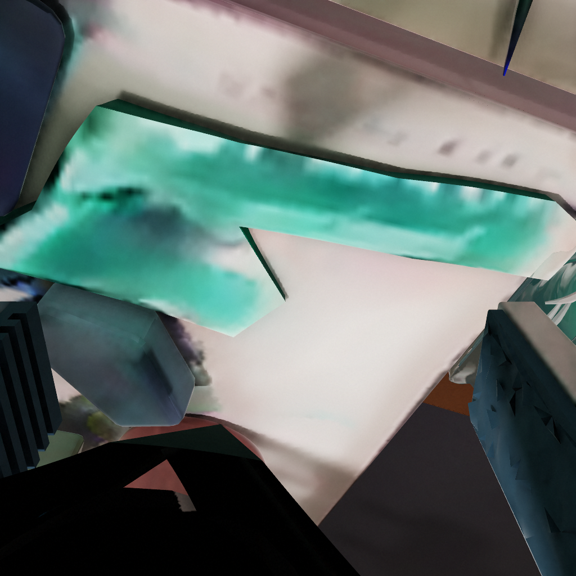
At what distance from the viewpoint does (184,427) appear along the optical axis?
26.2cm

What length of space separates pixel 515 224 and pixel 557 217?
0.01 meters

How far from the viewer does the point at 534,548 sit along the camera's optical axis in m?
0.07

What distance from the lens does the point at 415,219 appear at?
0.594 feet

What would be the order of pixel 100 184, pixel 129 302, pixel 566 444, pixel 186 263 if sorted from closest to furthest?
pixel 566 444 → pixel 100 184 → pixel 186 263 → pixel 129 302

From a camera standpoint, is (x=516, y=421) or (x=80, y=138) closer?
(x=516, y=421)

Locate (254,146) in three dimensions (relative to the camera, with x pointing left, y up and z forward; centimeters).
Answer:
(1.0, 4.3, 16.8)

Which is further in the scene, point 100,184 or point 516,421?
point 100,184

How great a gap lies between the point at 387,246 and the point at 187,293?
0.252 feet

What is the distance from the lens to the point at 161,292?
21.0 centimetres

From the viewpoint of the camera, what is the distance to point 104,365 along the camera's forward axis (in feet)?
0.71

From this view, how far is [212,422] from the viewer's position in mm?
269

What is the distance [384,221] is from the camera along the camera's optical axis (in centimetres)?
18.3

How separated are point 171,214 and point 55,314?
63mm

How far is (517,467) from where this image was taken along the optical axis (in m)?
0.08

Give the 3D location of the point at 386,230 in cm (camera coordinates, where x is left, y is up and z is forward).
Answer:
(-3.3, 1.9, 18.5)

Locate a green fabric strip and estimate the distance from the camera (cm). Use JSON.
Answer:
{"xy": [177, 214], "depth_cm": 18.5}
